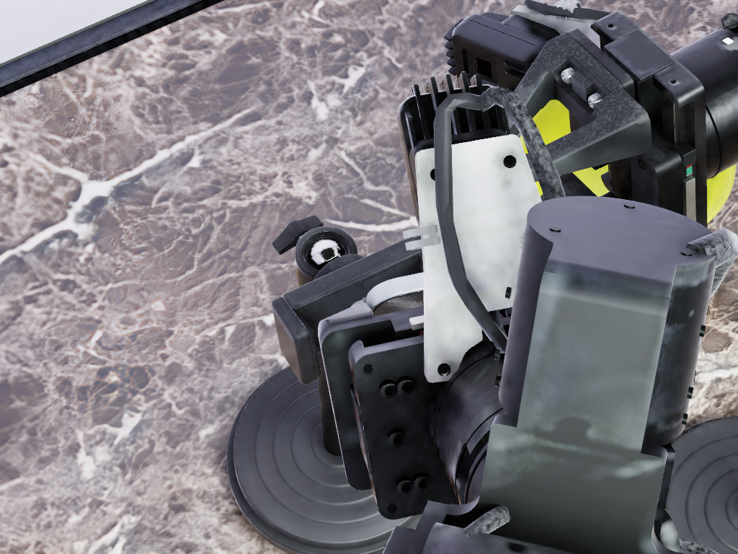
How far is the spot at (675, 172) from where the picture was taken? Approx. 87.0 cm
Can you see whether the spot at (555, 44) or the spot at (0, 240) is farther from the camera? The spot at (0, 240)
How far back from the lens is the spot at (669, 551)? Approx. 58.7 cm
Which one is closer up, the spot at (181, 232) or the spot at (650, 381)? The spot at (650, 381)
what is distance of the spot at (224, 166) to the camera Approx. 113.7 cm
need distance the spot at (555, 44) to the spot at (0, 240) Approx. 37.7 cm
